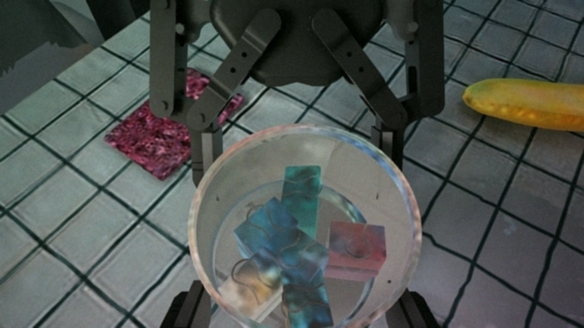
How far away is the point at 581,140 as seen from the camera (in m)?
0.302

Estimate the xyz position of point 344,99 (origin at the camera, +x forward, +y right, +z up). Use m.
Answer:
(0.320, 0.042, 0.053)

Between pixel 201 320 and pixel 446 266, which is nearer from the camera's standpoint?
pixel 201 320

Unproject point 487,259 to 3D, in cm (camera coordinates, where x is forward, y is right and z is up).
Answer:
(25.0, 12.3, -6.0)

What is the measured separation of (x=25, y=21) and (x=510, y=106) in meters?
0.530

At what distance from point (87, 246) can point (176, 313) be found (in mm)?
119

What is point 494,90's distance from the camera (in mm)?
291

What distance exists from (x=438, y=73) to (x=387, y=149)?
0.145ft

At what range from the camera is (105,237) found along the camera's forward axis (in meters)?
0.253

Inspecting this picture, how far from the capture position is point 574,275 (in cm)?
24.5

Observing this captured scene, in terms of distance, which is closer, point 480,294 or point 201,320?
point 201,320

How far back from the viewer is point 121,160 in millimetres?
284

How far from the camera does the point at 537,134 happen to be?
304 mm

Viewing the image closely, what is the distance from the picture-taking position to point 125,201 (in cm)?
26.7

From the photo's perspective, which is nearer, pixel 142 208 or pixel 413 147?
pixel 142 208

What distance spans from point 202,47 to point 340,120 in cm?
14.2

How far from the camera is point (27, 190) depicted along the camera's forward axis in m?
0.271
